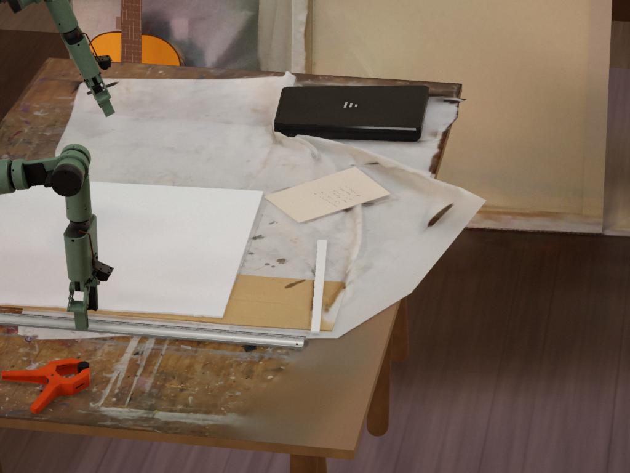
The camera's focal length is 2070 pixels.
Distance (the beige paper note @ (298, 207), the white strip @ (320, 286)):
0.33 m
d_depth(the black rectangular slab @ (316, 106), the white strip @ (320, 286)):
0.64 m
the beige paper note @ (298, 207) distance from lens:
4.32 m
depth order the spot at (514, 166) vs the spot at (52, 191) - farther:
the spot at (514, 166)
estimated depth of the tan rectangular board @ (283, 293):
4.02 m
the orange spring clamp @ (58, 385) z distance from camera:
3.71 m
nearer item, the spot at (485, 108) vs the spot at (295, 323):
the spot at (295, 323)
